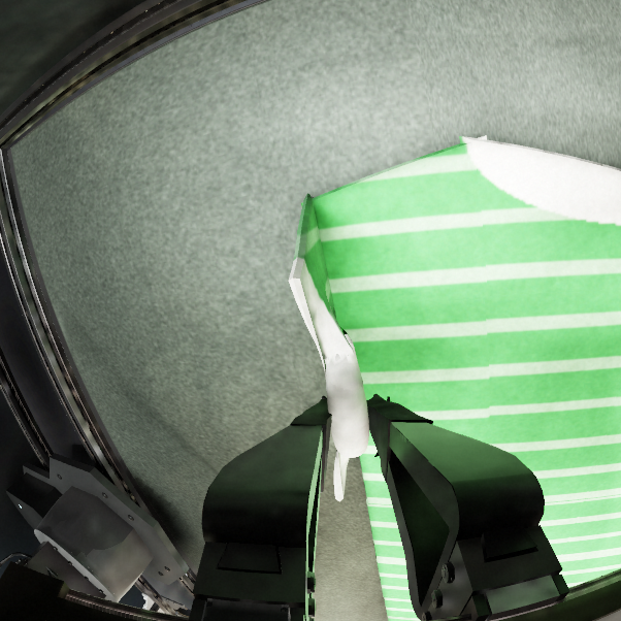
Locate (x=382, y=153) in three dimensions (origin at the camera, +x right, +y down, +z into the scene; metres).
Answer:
(0.033, -0.073, 0.164)

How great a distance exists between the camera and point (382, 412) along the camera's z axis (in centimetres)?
11.9

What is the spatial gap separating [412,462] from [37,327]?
1.094ft

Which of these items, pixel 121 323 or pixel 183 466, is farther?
pixel 183 466

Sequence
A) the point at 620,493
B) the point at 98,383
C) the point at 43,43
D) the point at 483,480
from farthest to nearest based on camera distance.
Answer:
1. the point at 98,383
2. the point at 620,493
3. the point at 43,43
4. the point at 483,480

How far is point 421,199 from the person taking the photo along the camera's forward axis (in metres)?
0.162

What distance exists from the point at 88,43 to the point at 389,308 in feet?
0.786

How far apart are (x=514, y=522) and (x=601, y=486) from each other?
0.697ft

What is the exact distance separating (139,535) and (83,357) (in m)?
0.206

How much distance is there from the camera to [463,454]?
0.257 ft

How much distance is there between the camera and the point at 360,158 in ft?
0.553

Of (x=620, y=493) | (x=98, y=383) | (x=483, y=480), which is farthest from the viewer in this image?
(x=98, y=383)

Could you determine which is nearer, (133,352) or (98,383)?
(133,352)

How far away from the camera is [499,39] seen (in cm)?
12.5

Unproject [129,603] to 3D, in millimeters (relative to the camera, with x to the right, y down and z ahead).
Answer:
(-338, 529, 494)

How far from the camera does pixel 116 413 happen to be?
1.023ft

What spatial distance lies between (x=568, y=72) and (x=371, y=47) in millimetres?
92

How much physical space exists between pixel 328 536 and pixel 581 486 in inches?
8.15

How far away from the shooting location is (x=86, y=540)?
0.949 ft

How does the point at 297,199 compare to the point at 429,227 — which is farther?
the point at 297,199

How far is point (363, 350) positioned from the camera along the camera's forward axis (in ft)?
0.650

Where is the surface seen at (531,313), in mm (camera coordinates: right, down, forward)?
(107, 1, 164)

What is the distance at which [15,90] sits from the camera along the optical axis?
0.190m
